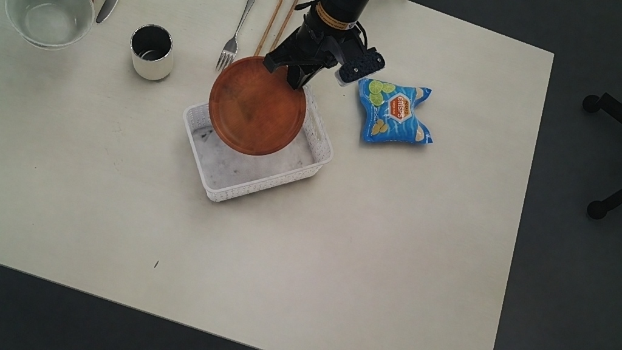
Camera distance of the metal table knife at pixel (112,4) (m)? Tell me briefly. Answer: Around 1.254 m.
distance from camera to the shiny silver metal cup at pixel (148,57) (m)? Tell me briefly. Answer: That's 1.231 m.
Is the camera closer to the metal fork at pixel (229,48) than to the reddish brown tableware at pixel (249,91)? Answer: No
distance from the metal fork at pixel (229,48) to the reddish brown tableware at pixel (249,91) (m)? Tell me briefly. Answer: Estimated: 0.223 m.
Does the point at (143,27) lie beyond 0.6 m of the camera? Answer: Yes
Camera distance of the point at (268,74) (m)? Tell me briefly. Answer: It's roughly 1.066 m from the lens.
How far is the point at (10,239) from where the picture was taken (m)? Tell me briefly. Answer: Close to 1.111 m.
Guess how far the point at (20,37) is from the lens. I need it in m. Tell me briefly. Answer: It's 1.210 m away.
